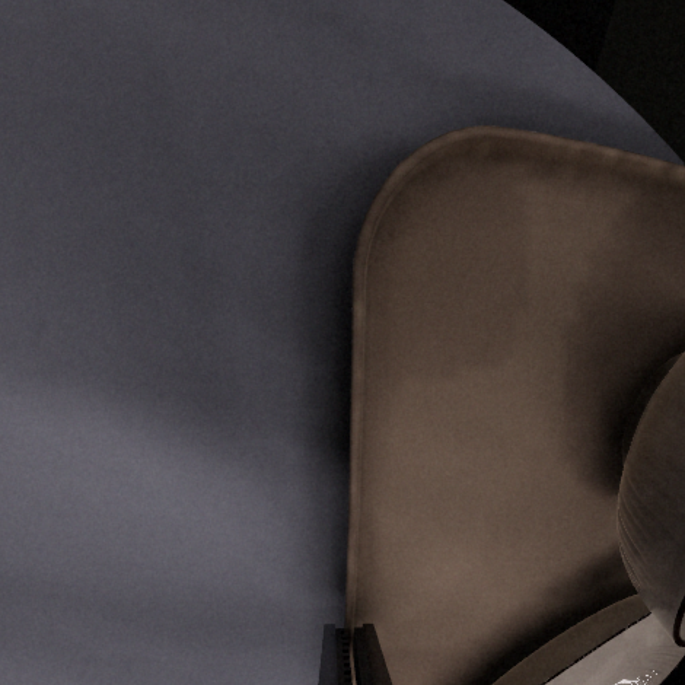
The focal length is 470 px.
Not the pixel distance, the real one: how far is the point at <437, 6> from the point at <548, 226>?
About 0.066 m.
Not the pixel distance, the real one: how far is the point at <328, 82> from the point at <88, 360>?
About 0.091 m.
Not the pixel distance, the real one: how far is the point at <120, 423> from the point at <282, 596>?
About 0.083 m.
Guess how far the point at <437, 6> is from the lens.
The depth is 0.102 m.
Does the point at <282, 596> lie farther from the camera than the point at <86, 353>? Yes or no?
yes
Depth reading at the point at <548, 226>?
Roughly 0.116 m from the viewpoint.
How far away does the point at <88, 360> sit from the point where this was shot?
That's 0.108 m.
